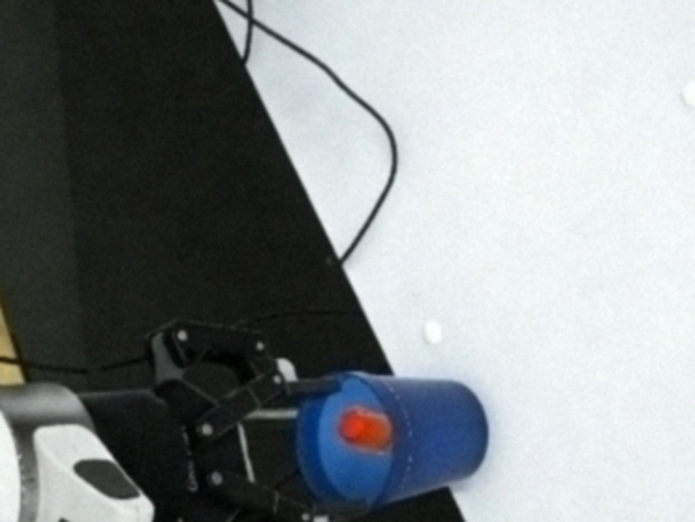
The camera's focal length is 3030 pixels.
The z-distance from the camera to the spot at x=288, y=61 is 1.75m.
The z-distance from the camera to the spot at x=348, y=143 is 1.72m.
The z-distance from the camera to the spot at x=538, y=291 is 1.62m.
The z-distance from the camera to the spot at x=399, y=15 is 1.69m.
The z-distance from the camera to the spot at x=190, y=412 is 1.50m.
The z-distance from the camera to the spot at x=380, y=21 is 1.70m.
